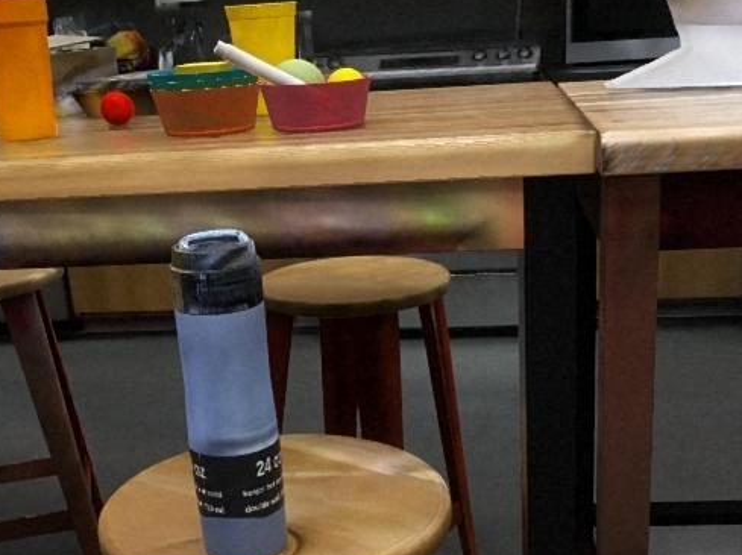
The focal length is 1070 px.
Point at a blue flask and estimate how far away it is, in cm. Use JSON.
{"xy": [229, 363], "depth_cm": 82.2}
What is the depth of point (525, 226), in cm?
102.6
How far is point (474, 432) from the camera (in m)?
2.933
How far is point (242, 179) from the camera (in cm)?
102.5
